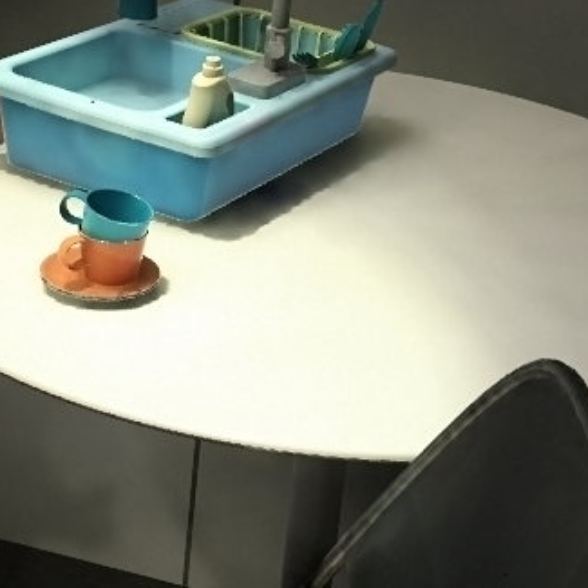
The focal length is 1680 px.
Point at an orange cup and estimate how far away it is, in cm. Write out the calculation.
Location: (96, 268)
Endpoints: (58, 252), (141, 259)
Size in the image = sqrt((141 - 58)**2 + (259 - 252)**2) = 83 px
True size ~ 6.9 cm
Depth = focal length * true size / size in the image = 1680 * 6.9 / 83 = 139.7 cm
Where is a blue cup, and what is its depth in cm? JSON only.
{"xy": [145, 6], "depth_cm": 170.0}
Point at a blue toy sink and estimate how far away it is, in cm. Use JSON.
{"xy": [114, 73], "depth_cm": 177.2}
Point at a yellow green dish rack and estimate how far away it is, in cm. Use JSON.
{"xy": [207, 22], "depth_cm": 180.7}
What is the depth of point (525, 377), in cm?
115.3
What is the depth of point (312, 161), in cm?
176.2
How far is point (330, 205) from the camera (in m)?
1.66
